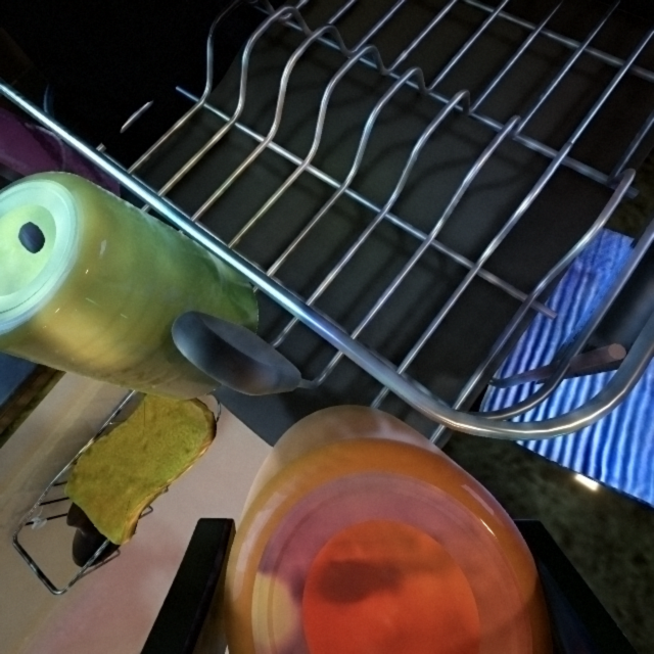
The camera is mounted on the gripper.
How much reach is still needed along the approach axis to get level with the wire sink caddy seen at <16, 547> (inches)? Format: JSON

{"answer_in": 6.4}

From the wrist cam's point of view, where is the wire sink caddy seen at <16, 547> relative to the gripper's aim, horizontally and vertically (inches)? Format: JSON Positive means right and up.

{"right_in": -10.6, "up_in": -7.2}

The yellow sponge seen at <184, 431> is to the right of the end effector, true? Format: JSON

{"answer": false}

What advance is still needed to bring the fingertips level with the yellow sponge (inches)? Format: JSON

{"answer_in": 7.0}

